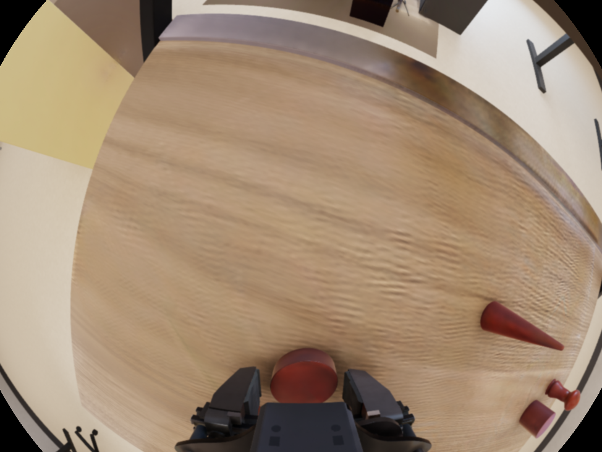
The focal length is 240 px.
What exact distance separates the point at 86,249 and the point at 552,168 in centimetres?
42.6

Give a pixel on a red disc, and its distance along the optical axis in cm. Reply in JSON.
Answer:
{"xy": [315, 385], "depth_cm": 11.6}

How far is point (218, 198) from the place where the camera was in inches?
5.34

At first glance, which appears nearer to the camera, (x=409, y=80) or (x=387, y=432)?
(x=387, y=432)

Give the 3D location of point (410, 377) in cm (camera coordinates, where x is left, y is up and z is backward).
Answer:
(-7.8, -10.8, -13.1)

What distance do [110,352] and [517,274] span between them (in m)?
0.347

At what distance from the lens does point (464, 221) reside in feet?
0.437

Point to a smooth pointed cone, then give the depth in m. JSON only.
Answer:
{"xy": [495, 319], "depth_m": 0.117}

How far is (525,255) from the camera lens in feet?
0.432

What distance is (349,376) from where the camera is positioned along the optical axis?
110 millimetres

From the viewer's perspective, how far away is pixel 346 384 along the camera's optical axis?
0.363 ft

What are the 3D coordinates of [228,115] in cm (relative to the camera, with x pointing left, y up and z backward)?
(4.7, 7.2, -13.7)

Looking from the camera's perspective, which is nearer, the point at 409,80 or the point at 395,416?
the point at 395,416

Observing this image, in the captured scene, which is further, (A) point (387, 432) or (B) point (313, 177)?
(B) point (313, 177)

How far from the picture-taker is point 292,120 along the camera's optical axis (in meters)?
0.136

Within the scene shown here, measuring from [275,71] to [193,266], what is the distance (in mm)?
141

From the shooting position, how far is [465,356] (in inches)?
5.14

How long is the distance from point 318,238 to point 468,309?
0.123 meters

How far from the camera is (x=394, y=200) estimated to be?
0.134 metres
